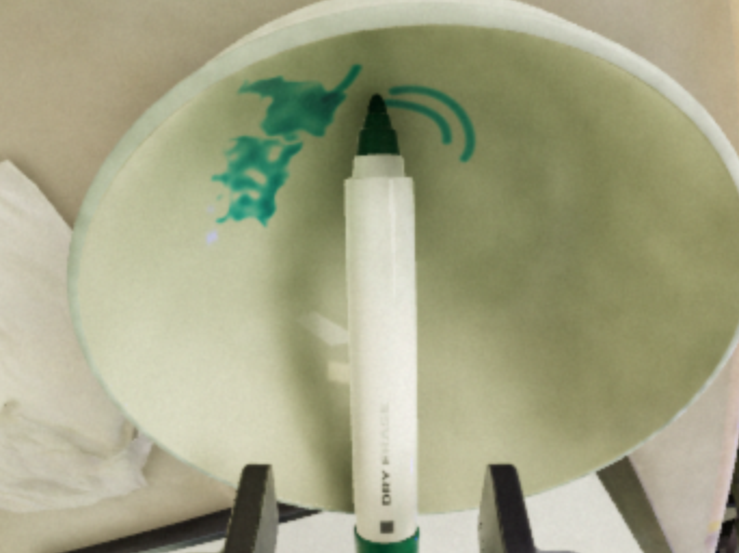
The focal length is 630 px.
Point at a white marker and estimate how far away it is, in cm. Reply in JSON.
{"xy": [374, 439], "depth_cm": 16.4}
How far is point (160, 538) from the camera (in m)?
0.365
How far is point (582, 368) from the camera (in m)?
0.183
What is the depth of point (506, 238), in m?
0.191
